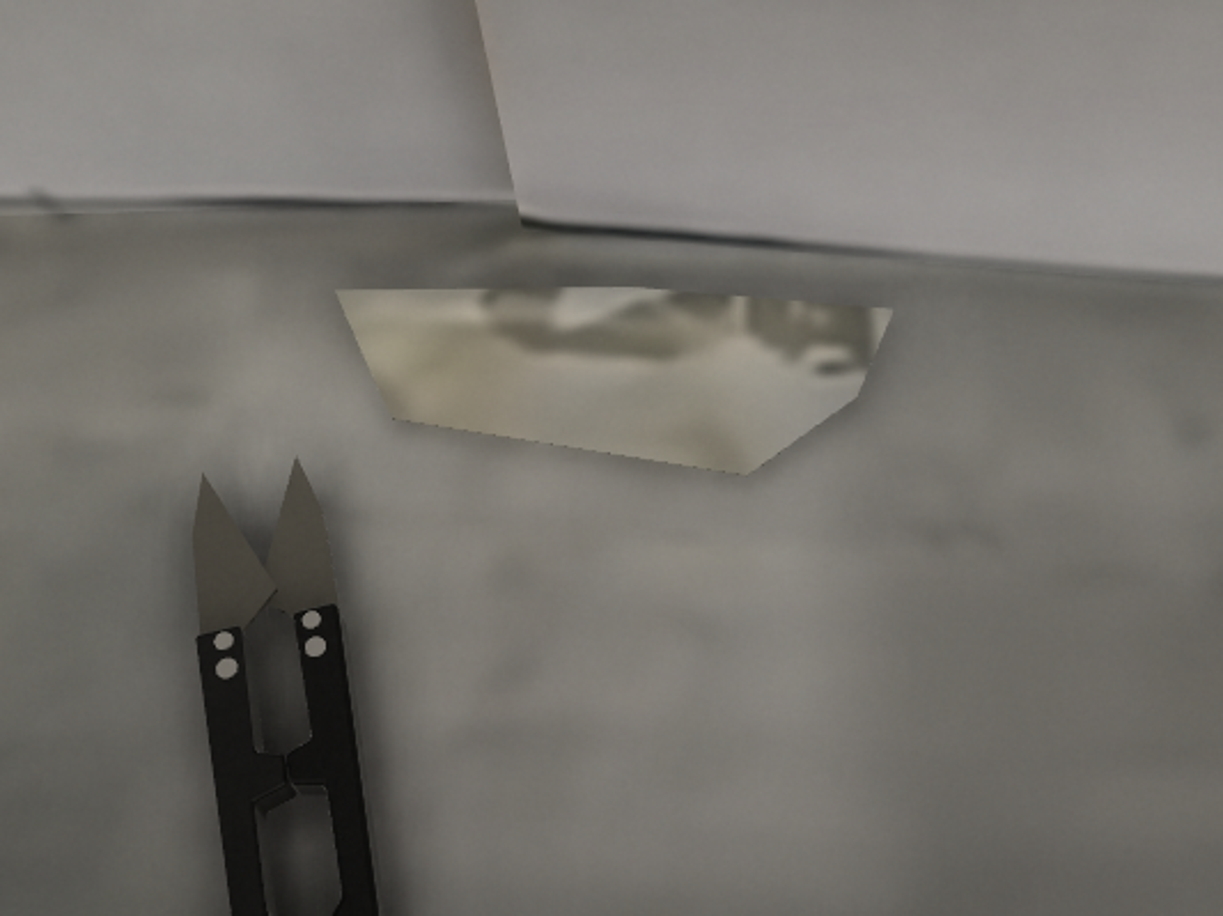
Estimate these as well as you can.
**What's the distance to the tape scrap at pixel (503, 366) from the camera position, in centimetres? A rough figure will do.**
Close to 26 centimetres.

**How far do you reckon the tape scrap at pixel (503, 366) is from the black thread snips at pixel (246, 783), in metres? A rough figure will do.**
Looks like 0.10 metres.

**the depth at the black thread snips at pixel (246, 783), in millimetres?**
Approximately 213 millimetres.

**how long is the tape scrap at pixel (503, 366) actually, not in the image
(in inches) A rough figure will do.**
I'd put the tape scrap at pixel (503, 366) at 4 inches.

